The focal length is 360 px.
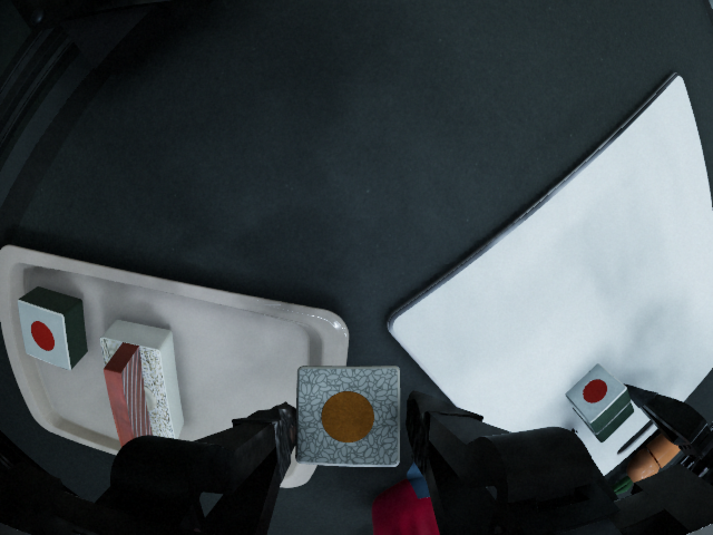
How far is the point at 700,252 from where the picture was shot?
8.29 inches

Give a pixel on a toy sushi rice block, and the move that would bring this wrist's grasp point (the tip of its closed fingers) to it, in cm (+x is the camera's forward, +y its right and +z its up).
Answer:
(168,411), offset (3.7, -10.0, -2.3)

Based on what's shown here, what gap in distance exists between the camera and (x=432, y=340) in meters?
0.20

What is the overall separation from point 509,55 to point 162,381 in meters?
0.25

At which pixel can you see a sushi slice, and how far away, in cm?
(601, 386), 21.0 cm

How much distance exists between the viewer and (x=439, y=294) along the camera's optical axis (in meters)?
0.19

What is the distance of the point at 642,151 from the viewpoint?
0.567ft

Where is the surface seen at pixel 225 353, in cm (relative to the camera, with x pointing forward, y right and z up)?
(18.5, -7.2, -4.7)

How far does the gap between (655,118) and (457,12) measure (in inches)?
6.01

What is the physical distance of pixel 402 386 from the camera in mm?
211

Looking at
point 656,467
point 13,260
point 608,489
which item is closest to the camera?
point 13,260

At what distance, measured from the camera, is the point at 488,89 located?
158 millimetres

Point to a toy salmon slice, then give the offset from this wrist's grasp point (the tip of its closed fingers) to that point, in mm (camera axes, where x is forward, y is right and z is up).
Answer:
[129,420], offset (9, -107, -18)

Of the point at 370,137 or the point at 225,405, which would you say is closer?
the point at 370,137

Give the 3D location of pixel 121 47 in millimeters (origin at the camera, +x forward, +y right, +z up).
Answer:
(104, -94, 88)

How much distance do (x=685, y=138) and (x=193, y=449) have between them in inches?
12.75

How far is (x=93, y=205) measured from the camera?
151 mm

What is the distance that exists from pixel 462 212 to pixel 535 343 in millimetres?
102

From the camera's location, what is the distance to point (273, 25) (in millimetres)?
136
